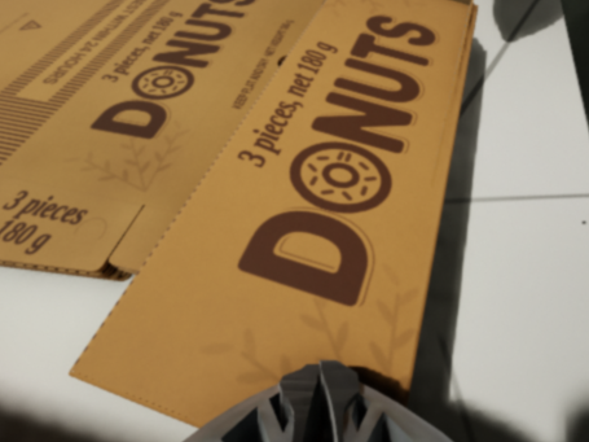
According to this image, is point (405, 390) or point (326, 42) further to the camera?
point (326, 42)

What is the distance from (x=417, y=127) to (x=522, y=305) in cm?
9.6

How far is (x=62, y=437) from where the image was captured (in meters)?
0.153

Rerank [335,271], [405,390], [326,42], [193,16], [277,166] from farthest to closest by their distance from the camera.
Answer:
[193,16]
[326,42]
[277,166]
[335,271]
[405,390]

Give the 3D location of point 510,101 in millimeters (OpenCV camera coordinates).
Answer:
(150, -83, 246)

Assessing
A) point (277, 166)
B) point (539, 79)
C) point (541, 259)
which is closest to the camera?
point (277, 166)

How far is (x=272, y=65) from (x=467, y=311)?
0.667 feet

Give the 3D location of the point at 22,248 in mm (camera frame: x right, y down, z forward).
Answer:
(-127, 13, 188)

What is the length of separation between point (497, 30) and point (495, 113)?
11.0 centimetres

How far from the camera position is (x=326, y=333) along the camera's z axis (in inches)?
4.50

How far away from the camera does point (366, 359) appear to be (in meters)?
0.109

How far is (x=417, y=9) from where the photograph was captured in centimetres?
23.0

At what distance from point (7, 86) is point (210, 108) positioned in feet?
0.467

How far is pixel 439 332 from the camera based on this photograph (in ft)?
0.531

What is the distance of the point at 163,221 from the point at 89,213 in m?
0.039

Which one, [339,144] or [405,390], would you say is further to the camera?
[339,144]

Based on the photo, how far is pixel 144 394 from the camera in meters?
0.107

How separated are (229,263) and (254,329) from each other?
2.5cm

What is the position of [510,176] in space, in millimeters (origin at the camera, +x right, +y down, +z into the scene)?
(127, -26, 209)

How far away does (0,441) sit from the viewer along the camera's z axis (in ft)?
0.507

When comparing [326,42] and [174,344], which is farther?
[326,42]

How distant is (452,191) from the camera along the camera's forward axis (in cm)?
20.6

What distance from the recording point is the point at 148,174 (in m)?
0.210
